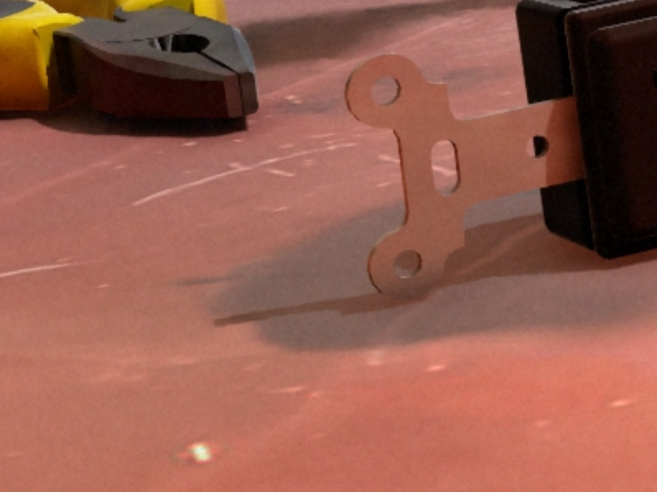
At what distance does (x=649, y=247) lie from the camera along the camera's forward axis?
1.112ft

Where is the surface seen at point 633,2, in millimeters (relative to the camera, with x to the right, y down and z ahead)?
(36, -29, 333)

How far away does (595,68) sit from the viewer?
331 mm

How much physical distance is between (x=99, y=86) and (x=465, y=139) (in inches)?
6.22

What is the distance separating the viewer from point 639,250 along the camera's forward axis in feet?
1.111

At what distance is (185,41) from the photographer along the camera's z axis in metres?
0.481

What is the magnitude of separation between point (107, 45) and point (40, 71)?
0.84 inches

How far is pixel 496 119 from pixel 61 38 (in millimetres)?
177

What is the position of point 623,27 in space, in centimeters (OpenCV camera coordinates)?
(3.5, -2.6, 33.1)

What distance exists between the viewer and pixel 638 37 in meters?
0.330

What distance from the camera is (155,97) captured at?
0.465m

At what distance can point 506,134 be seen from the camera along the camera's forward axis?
1.093ft

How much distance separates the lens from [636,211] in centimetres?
33.4

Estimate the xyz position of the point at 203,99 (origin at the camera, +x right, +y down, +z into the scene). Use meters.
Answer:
(-0.020, -0.024, 0.457)

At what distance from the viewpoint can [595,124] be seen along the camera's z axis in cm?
33.3
